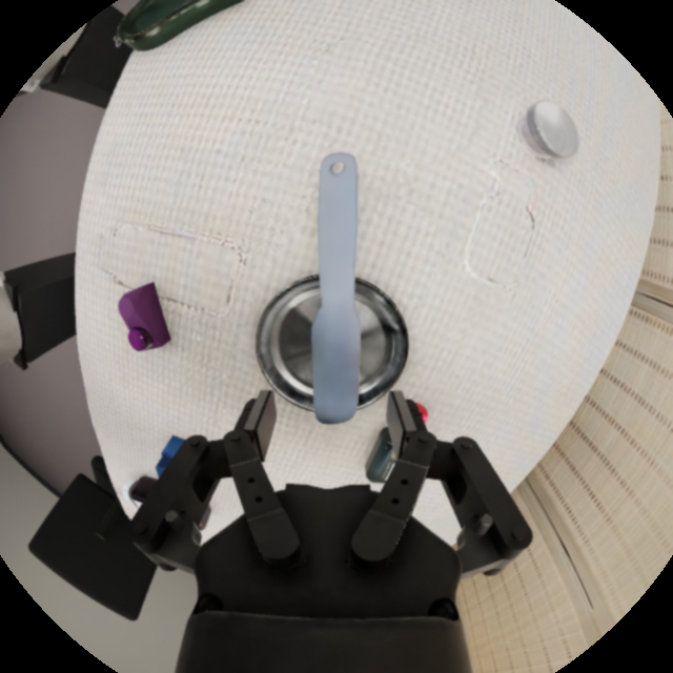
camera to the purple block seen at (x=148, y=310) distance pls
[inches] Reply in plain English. That's 9.0in.
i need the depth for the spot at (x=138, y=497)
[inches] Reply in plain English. Approximately 12.2in.
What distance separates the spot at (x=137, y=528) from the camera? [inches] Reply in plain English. About 2.3in from the camera.
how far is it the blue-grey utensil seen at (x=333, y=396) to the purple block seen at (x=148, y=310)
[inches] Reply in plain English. ~7.8in
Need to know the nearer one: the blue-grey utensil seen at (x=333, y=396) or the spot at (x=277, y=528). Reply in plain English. I'd say the spot at (x=277, y=528).
